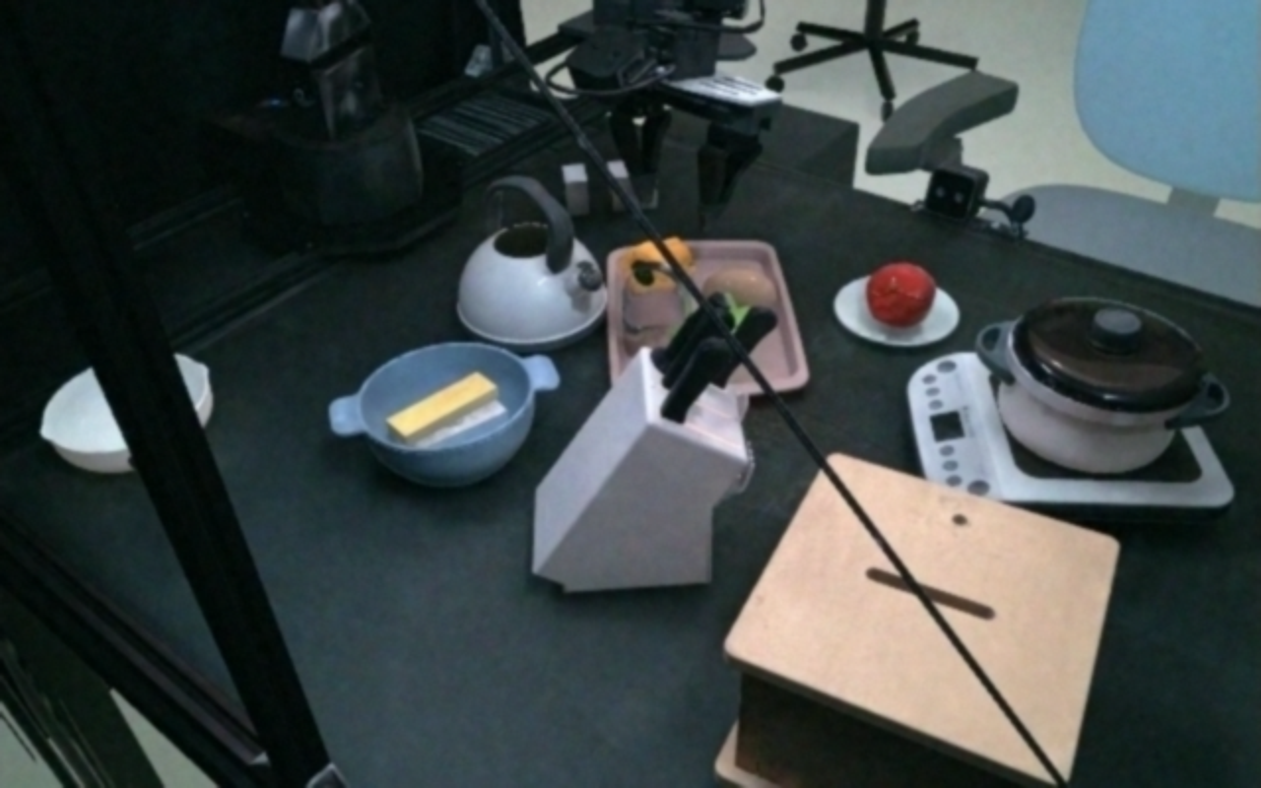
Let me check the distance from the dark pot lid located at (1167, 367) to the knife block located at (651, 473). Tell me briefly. About 32.0 centimetres, straight-line.
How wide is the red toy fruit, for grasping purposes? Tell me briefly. Close to 5.3 centimetres.
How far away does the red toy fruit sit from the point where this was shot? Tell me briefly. 80.4 centimetres, roughly.
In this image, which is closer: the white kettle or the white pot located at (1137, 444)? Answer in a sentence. The nearer one is the white pot.
